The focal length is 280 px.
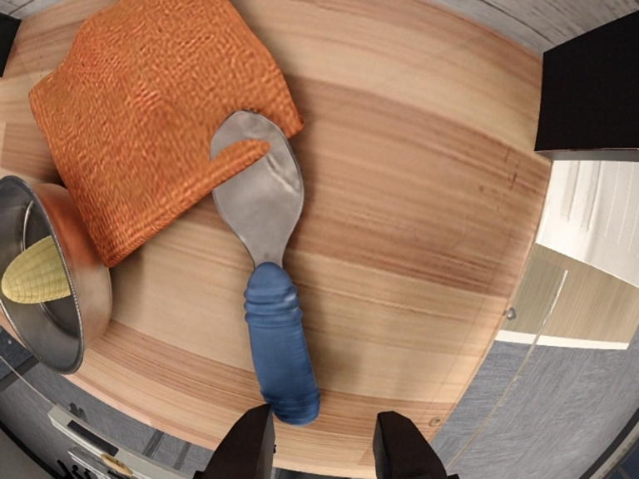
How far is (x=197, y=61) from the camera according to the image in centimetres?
7.6

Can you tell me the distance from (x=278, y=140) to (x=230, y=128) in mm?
15

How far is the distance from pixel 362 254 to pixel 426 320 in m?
0.039

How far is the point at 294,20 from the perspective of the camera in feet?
0.261

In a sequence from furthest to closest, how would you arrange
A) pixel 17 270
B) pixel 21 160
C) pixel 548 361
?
pixel 548 361 > pixel 21 160 > pixel 17 270

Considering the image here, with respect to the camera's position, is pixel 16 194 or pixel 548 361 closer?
pixel 16 194

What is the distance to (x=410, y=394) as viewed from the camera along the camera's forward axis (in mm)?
111

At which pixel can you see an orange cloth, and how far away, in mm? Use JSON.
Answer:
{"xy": [184, 82], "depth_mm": 78}

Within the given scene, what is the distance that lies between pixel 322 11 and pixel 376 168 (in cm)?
6.3

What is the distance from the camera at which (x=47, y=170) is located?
0.092 m

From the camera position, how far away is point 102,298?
9.4cm

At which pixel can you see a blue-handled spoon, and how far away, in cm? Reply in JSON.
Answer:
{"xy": [255, 212], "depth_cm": 9.0}

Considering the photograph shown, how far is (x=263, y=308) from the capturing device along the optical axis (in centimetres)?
8.7

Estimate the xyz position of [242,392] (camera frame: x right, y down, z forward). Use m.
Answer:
(-0.036, 0.071, 0.113)

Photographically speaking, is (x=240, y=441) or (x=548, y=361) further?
(x=548, y=361)

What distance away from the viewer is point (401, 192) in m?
0.092

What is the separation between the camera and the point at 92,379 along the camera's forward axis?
4.71 inches

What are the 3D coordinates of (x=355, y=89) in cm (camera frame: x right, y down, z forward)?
(1.2, -5.1, 8.5)

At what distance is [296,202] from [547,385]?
1.409 metres
